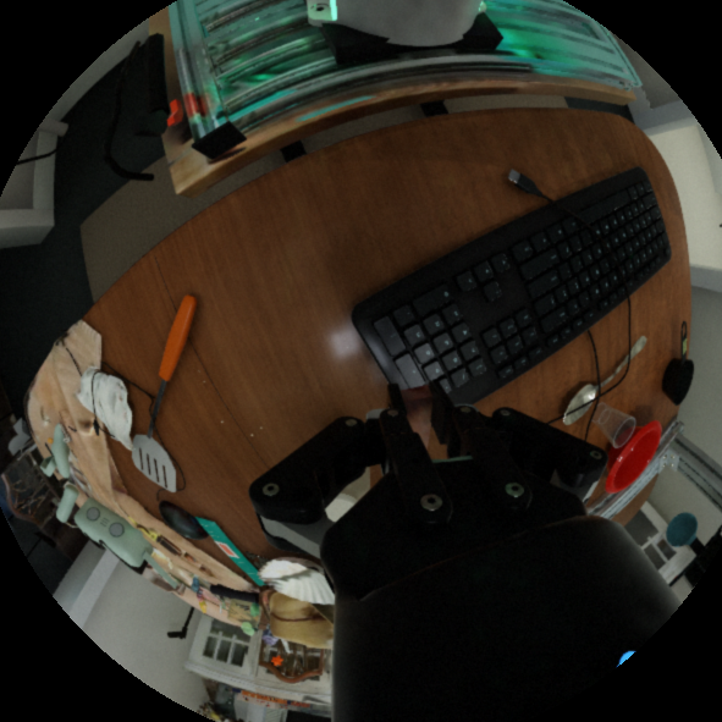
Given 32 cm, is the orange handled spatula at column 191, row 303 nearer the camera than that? Yes.
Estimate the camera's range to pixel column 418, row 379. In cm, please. 24.6 cm.
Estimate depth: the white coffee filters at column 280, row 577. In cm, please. 39.6 cm.
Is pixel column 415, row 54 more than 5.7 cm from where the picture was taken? Yes.
